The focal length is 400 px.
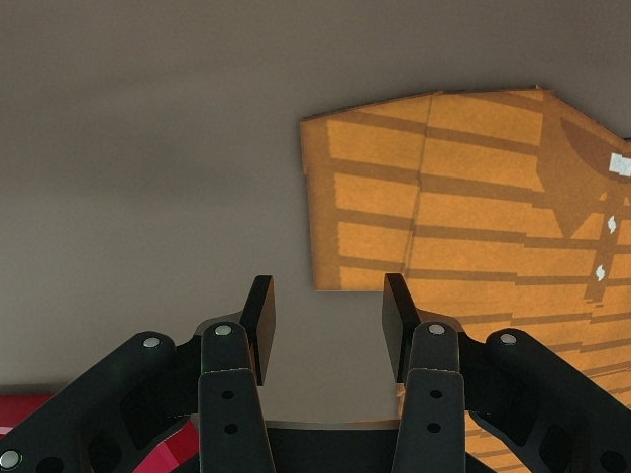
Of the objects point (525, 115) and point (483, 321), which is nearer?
point (525, 115)

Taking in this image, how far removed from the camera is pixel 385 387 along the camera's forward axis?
25.5 cm

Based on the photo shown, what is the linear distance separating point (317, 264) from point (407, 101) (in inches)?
3.98

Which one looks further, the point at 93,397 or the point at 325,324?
the point at 325,324

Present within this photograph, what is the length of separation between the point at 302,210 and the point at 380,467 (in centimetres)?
16.6

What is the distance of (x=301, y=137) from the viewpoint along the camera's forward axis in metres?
0.199

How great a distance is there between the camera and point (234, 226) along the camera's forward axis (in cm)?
21.7

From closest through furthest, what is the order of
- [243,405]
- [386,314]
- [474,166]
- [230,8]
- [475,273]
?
1. [243,405]
2. [386,314]
3. [230,8]
4. [474,166]
5. [475,273]

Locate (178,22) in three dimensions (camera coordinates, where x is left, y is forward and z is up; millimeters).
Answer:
(73, 181, 114)

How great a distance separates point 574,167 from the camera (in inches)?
8.06

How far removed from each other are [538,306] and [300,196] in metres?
0.174

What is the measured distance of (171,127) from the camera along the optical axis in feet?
0.652

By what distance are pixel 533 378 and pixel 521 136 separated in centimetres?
16.6

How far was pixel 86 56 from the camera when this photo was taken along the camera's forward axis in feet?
0.600

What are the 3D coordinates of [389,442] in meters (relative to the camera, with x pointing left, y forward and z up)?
(-0.013, 0.065, -0.038)

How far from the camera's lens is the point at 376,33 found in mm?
186

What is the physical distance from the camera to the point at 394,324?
11.8 centimetres

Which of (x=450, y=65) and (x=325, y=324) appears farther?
(x=325, y=324)

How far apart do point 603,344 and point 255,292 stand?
28.6 cm

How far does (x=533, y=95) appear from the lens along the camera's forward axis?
19.1 centimetres

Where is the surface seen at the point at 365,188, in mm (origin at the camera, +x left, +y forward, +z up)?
(-27, 207, 26)

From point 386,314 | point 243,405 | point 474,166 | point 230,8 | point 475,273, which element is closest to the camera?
point 243,405

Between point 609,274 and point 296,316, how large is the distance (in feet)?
0.735
